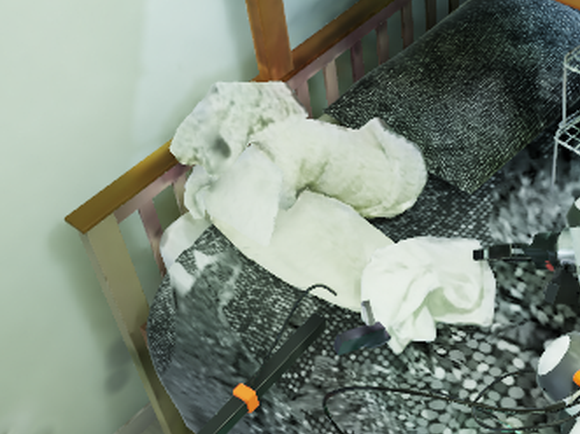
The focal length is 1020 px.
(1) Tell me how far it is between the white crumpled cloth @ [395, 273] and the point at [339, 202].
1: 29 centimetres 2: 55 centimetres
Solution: 1
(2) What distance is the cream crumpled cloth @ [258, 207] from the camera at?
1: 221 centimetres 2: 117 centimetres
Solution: 1
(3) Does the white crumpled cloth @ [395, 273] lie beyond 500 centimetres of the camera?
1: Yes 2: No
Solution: 2
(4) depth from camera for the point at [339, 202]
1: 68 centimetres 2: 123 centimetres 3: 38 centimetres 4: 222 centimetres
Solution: 4
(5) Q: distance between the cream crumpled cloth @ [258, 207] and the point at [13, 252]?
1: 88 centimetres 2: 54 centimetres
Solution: 2
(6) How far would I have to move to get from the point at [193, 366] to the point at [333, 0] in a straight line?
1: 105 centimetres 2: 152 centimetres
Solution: 1
